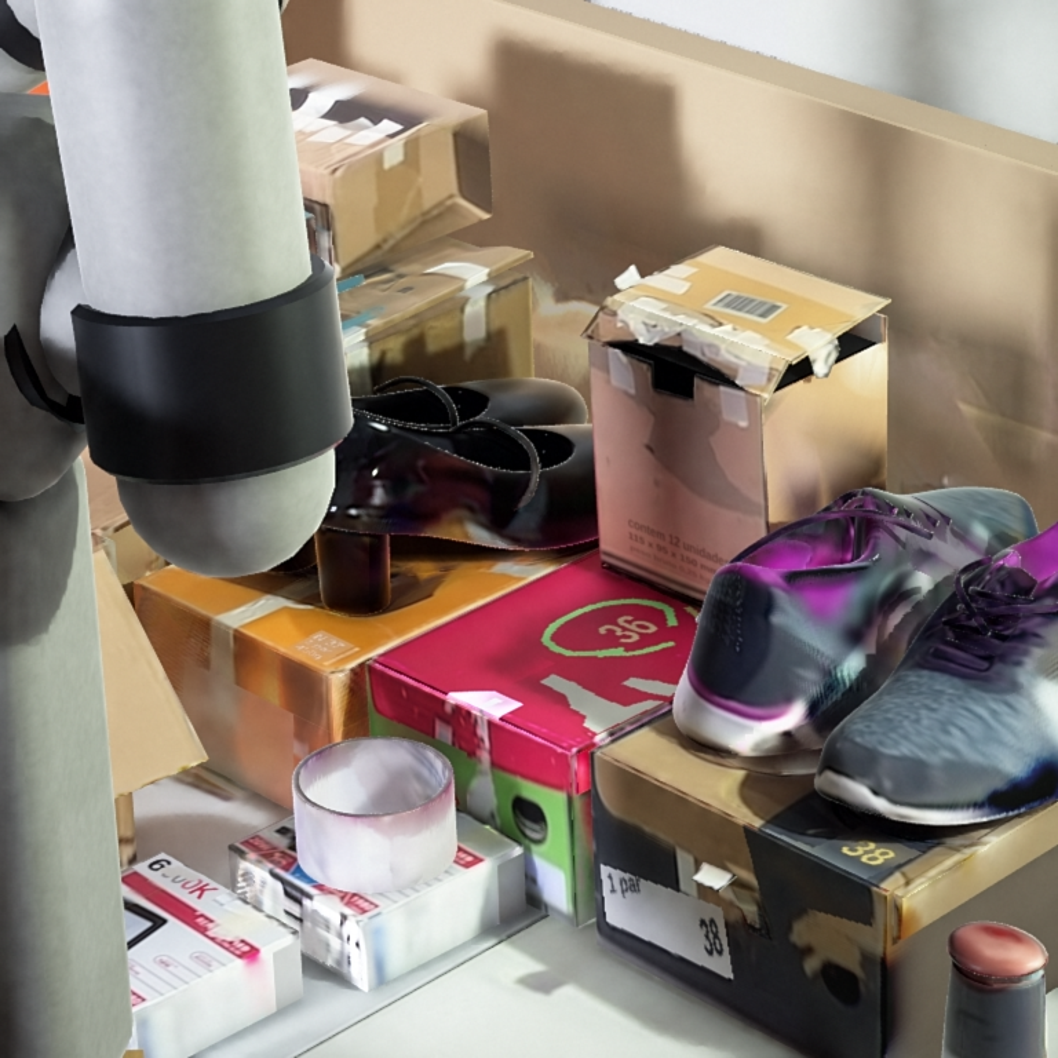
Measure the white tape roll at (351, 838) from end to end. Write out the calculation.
Real size ≈ 7.8 cm
Endpoints: (294, 820), (454, 809)
Size in the image = √((454 − 294)² + (820 − 809)²) = 160 px
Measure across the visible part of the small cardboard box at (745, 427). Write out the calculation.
Real size ≈ 15.3 cm
Endpoints: (592, 424), (886, 431)
Size in the image = √((886 − 592)² + (431 − 424)²) = 294 px
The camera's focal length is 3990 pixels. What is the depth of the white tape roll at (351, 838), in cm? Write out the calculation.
Depth = focal length × real size ÷ size in the image = 3990 × 7.8 ÷ 160 = 194.5 cm
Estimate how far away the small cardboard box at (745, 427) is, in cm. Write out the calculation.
Depth = focal length × real size ÷ size in the image = 3990 × 15.3 ÷ 294 = 207.6 cm
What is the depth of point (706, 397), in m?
2.010
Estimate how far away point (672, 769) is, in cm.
190.4
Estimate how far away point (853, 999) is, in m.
1.843
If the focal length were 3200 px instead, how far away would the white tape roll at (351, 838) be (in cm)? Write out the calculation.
Depth = focal length × real size ÷ size in the image = 3200 × 7.8 ÷ 160 = 156.0 cm
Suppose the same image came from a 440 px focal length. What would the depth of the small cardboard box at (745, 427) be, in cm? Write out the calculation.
Depth = focal length × real size ÷ size in the image = 440 × 15.3 ÷ 294 = 22.9 cm
